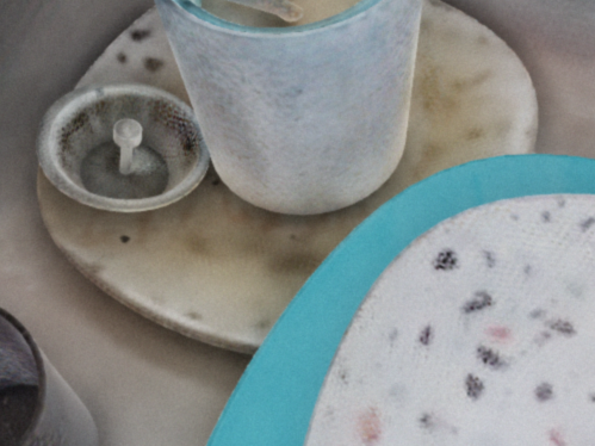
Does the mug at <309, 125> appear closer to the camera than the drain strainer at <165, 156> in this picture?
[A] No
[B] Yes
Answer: [B] Yes
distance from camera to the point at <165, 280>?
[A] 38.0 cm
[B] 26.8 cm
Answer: [B] 26.8 cm
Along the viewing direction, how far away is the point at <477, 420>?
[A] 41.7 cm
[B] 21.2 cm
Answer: [B] 21.2 cm
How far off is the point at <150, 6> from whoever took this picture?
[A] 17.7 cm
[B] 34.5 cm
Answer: [B] 34.5 cm
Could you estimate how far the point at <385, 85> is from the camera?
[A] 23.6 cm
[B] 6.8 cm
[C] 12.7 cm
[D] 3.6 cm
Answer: [A] 23.6 cm
